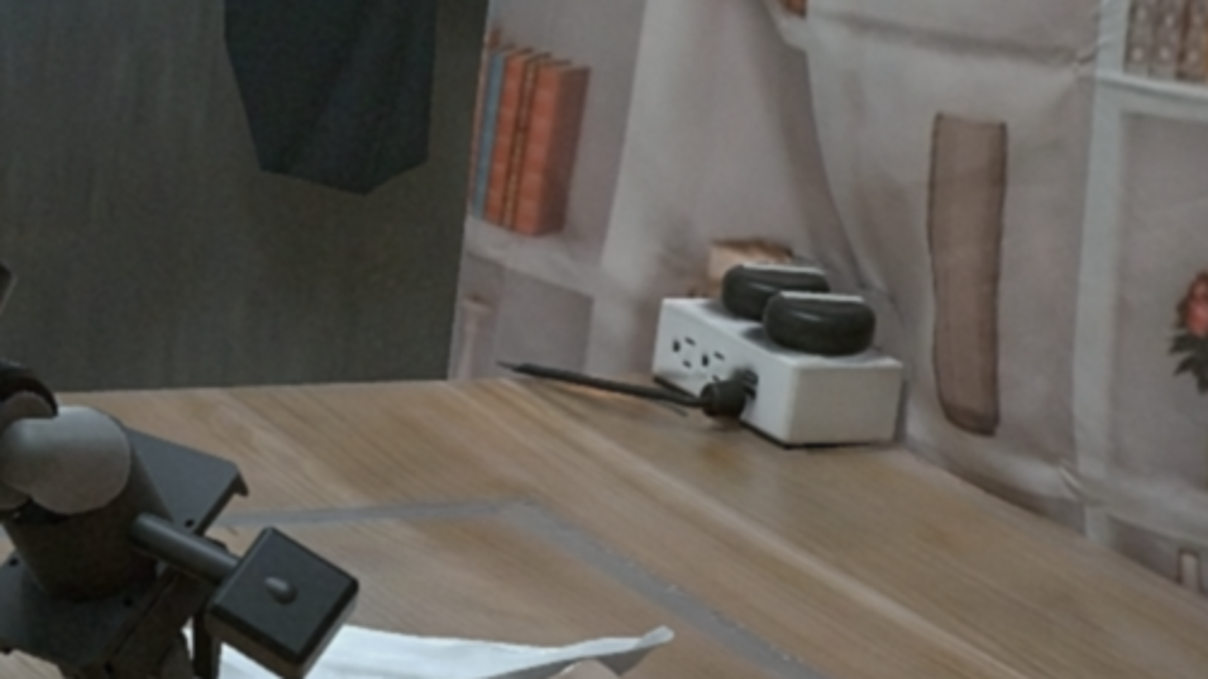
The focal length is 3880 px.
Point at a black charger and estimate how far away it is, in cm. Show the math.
Location: (836, 321)
Edge pixels: (763, 323), (875, 323)
Size in the image = 875 − 763 = 112 px
Actual size ≈ 5.9 cm
Depth = focal length × actual size / size in the image = 3880 × 5.9 / 112 = 204.4 cm
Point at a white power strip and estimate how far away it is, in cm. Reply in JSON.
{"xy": [826, 388], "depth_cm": 204.2}
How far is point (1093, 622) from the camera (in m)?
1.810
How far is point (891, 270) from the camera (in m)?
2.065
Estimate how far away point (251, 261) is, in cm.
340.5
